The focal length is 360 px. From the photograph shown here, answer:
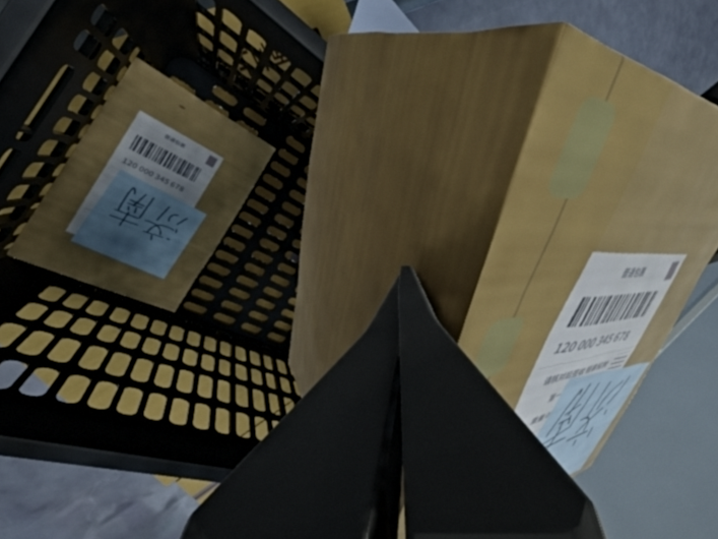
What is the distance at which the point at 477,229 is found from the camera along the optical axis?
3.18 inches

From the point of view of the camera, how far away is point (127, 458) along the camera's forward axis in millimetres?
292

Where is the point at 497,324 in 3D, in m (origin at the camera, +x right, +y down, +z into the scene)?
(0.039, 0.015, 0.095)

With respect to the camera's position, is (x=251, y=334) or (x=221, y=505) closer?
(x=221, y=505)

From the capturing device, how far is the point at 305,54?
260 mm

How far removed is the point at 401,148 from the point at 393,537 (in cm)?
10.0

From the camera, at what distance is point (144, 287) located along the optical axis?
0.39 m

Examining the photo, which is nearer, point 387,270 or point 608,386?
point 387,270

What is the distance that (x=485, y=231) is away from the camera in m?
0.08

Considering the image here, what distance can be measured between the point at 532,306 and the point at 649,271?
60 millimetres

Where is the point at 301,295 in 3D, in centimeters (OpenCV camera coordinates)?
(-3.0, 1.4, 21.7)

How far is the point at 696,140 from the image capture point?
0.294 feet

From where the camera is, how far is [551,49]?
0.06 m

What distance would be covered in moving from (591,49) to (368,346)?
7.1cm

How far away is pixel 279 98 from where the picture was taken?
0.49 m

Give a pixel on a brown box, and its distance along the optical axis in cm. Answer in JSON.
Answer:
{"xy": [147, 213], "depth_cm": 37.6}

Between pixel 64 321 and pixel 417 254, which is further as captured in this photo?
pixel 64 321

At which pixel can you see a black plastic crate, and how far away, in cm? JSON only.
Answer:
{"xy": [1, 420], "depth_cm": 27.2}

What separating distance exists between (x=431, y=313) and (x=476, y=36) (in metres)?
0.06
